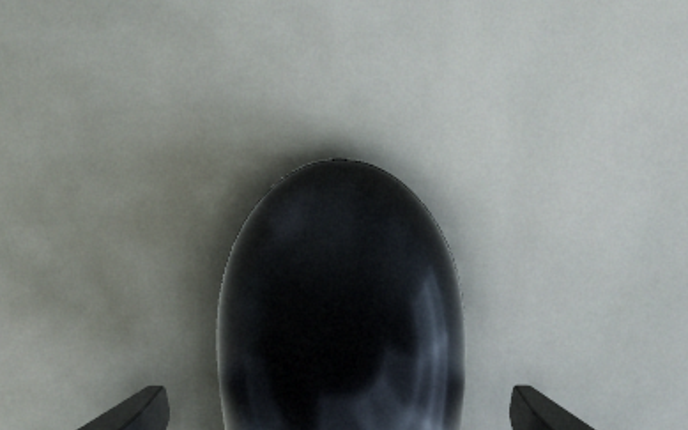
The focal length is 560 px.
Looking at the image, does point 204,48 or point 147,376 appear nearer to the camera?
point 204,48

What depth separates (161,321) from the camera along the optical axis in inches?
5.74

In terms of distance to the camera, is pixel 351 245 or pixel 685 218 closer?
pixel 351 245

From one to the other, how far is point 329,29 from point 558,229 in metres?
0.070

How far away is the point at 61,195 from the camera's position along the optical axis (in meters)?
0.132

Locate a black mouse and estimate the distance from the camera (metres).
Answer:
(294, 328), 0.107 metres

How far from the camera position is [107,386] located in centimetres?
15.5

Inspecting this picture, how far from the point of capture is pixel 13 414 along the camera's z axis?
0.523 ft

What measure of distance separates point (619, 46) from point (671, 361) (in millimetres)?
87

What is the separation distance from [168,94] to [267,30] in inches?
1.01

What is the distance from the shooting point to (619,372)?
0.150 meters

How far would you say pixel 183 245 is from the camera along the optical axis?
13.7 cm

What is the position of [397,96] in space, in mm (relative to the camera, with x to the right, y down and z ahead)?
(11, -26, 121)

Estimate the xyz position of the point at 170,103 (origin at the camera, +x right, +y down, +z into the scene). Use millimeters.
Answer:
(-37, -24, 123)

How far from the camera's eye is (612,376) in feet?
0.495

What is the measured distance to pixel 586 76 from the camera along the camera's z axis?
0.119 m

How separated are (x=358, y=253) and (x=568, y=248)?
0.192ft
